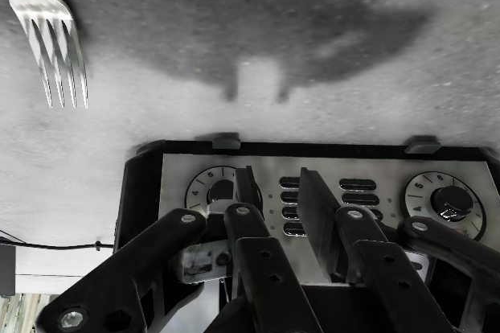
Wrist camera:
1. Where does the point at column 90, row 51 sit, left or right, with respect to the gripper?
A. right B. left
B
2. The distance from the gripper fingertips to the point at column 423, row 36 is what?
A. 0.098 m B. 0.150 m
A
3. To grab the point at column 481, row 10, do I steer left or right?
A. right B. left
A
